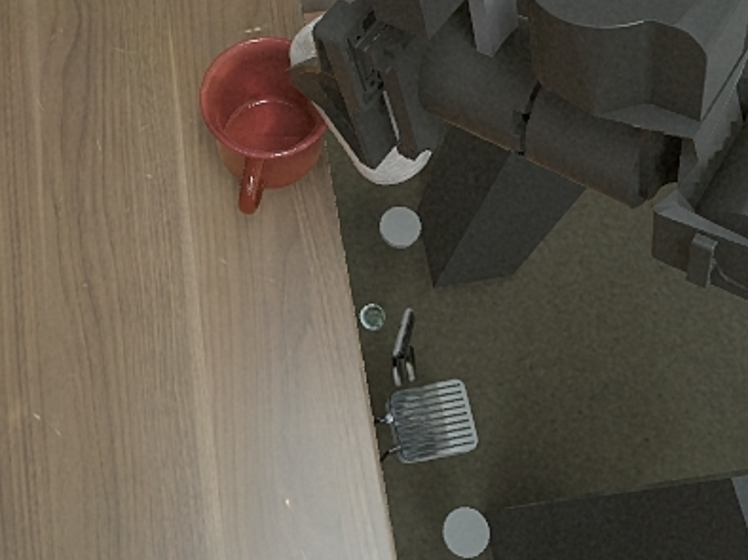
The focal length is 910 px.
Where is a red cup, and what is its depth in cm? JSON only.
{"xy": [289, 130], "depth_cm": 70.3}
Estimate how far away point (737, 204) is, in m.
0.319
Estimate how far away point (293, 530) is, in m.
0.595
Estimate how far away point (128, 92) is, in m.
0.716
